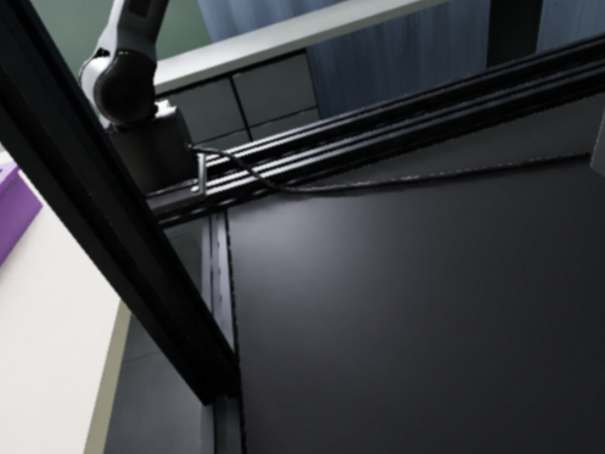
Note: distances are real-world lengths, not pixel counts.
1. How much distance lies between the spot at pixel column 152, row 202 and the spot at pixel column 46, row 168, point to point?
about 0.311 m
2. Tell me: the spot at pixel column 135, row 289 or the spot at pixel column 152, row 202, which is nearer the camera?
the spot at pixel column 135, row 289
3. Which one is closer to the lens, the spot at pixel column 46, row 168 or the spot at pixel column 275, row 112, in this image?
the spot at pixel column 46, row 168
4. The spot at pixel column 401, row 179: more than 1 m from the lens or not? (yes/no)
no
5. I need to know: is the spot at pixel column 44, row 96 over 0.3 m from the camera? (yes/no)
no
6. distance from the spot at pixel column 275, row 112 to the spot at pixel column 135, row 289?
about 1.020 m
7. Determine the distance from the spot at pixel column 44, row 96 to the spot at pixel column 398, row 93.
about 1.520 m
8. Quick one: depth of the spot at pixel column 398, row 93?
about 1.516 m
